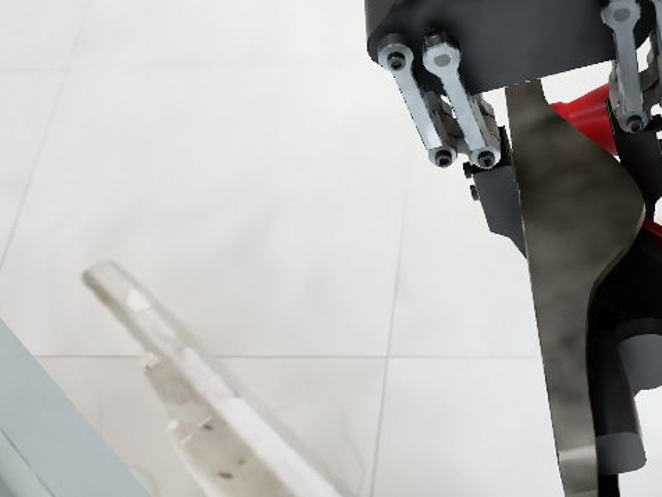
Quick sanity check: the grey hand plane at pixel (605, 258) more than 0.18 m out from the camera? yes
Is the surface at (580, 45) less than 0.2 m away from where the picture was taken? no
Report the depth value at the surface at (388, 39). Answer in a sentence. That's 0.435 m.
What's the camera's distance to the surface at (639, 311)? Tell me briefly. Roughly 0.462 m from the viewpoint.
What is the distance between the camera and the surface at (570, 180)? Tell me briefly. Approximately 0.478 m.
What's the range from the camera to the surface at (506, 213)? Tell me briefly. Close to 0.487 m.
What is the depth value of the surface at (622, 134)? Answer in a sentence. The surface at (622, 134) sits about 0.467 m away.
